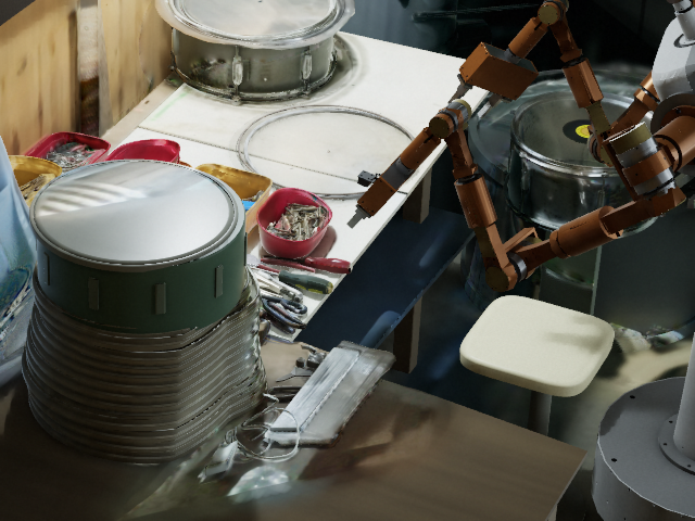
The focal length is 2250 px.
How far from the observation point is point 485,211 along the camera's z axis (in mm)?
4365

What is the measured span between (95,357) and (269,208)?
853mm

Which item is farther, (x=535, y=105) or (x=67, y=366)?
(x=535, y=105)

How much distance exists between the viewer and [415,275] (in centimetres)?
530.4

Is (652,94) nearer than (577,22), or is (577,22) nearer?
(652,94)

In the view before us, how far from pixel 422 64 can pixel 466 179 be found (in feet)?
3.613

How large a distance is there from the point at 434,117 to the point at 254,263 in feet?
1.785

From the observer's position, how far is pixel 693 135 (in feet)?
13.950

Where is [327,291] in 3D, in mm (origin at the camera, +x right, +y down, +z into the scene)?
(-40, 62, 4513)

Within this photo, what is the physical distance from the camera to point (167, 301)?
391.3 centimetres

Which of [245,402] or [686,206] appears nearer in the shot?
[245,402]

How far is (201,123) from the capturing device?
16.787 feet

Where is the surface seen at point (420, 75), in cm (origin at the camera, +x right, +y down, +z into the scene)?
(17.5, -44.2, 536.5)

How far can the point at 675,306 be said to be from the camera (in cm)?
587.5

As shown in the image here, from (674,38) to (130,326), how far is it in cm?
131.0

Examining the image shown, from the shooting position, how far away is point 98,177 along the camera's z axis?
4106 millimetres

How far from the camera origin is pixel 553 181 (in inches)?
213.14
